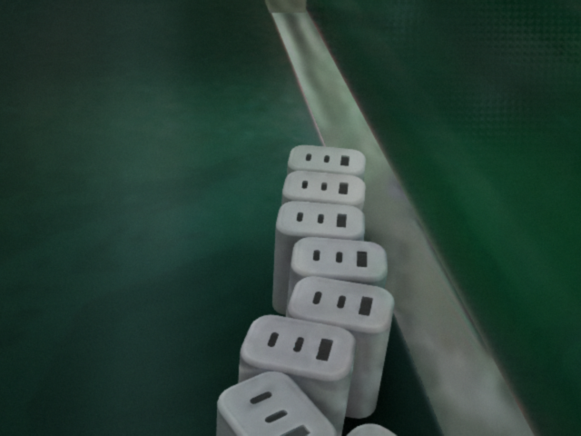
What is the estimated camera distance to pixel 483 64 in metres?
0.694

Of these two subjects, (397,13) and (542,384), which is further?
(397,13)

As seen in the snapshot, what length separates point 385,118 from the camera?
1.916 ft

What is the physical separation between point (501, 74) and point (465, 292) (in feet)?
1.101

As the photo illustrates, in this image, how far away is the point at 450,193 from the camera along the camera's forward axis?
49.0 cm

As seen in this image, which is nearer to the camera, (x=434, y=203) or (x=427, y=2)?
(x=434, y=203)

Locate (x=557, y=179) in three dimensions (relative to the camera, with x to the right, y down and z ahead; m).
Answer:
(0.186, -0.027, 0.512)

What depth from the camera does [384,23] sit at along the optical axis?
78.3cm

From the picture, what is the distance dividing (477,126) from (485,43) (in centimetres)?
20.2

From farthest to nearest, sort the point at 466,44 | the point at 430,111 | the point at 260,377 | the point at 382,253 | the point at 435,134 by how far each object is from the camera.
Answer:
the point at 466,44 → the point at 430,111 → the point at 435,134 → the point at 382,253 → the point at 260,377

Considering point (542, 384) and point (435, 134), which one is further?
point (435, 134)

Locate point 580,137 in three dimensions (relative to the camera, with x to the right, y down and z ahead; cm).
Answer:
(22.5, -6.2, 56.9)

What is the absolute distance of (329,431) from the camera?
0.818 ft

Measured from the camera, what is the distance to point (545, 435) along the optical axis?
32.0cm

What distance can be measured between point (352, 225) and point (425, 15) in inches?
20.48

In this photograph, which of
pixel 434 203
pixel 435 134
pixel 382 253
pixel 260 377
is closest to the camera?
pixel 260 377

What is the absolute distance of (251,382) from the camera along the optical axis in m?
0.267

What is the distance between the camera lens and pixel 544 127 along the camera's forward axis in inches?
22.91

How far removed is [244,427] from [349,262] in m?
0.105

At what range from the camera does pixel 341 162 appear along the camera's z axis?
0.428 m

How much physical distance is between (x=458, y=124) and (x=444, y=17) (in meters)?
0.273

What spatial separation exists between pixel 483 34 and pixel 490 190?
1.067 ft

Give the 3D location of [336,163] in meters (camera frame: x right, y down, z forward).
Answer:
(0.025, -0.030, 0.409)
